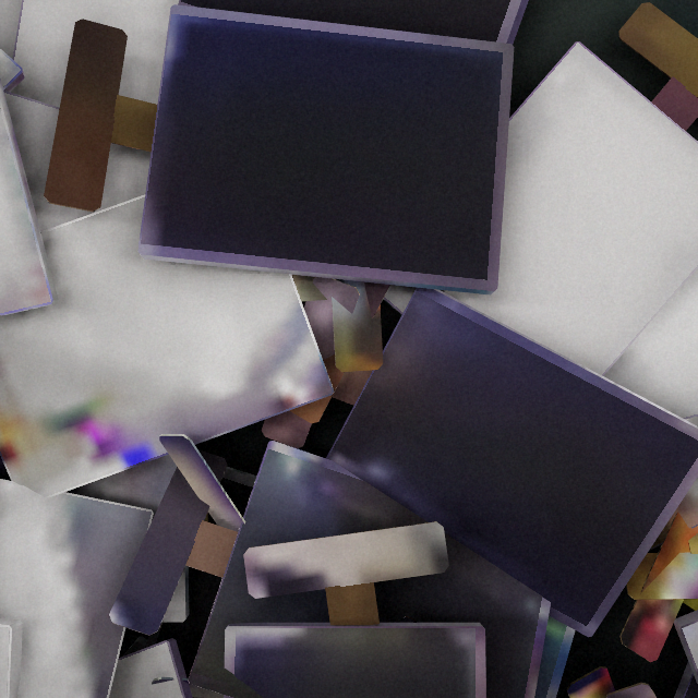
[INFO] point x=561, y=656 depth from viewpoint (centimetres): 12.0
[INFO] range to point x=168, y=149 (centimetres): 10.7
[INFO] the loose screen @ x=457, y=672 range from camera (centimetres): 10.9
